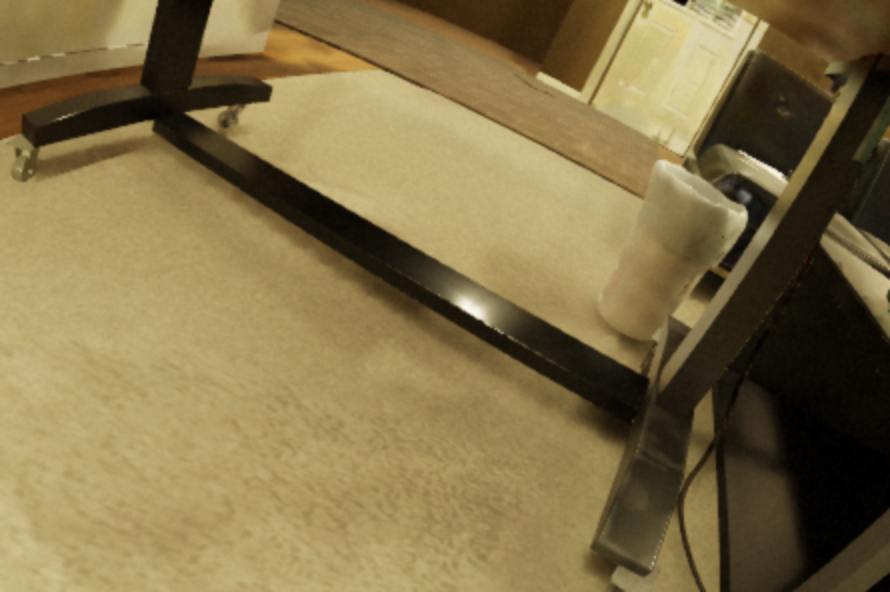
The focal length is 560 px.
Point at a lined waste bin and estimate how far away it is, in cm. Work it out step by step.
Position in the image: (629, 303)
Edges: (630, 335), (706, 182)
Size in the image = sqrt((706 - 630)^2 + (335 - 182)^2) = 171 px
Real size: about 37.2 cm
Distance = focal length * real size / size in the image = 560 * 37.2 / 171 = 121.8 cm
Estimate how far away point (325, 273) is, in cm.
89.8
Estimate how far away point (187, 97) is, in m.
0.966
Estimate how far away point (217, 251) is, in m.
0.809
